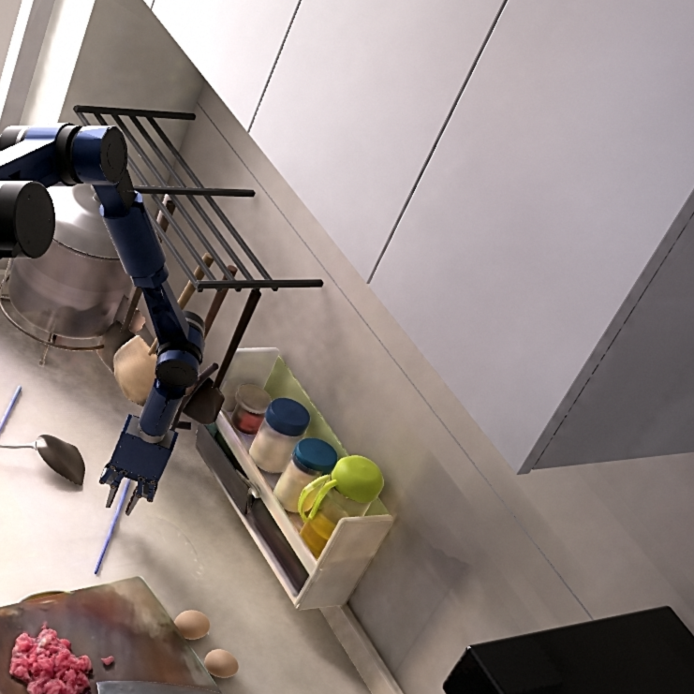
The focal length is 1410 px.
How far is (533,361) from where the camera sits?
141.6 cm

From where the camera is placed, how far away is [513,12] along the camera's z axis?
142.5 centimetres

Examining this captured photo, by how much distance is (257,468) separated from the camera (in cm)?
228.2

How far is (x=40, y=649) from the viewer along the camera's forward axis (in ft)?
6.311

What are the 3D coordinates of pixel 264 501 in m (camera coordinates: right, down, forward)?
(-0.133, 0.249, 2.261)

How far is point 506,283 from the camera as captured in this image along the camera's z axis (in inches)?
56.83

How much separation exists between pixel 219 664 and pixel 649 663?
698 mm

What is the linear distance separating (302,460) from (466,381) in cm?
75.5

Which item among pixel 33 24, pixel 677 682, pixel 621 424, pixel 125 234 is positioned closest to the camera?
pixel 621 424

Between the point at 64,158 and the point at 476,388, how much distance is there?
0.643m

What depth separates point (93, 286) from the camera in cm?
241.4

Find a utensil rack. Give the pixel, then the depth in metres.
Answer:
[260, 284], 2.204 metres

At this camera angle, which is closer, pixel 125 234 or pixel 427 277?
pixel 427 277

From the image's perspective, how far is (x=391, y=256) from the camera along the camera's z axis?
1.587m

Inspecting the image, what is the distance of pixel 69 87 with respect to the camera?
7.912 ft

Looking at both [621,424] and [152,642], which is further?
[152,642]

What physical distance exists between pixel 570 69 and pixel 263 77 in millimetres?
527

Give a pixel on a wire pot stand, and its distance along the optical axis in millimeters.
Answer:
(11, 321), 2469 millimeters

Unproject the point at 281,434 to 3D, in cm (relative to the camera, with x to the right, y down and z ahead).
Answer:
(-10.6, 14.0, 226.7)
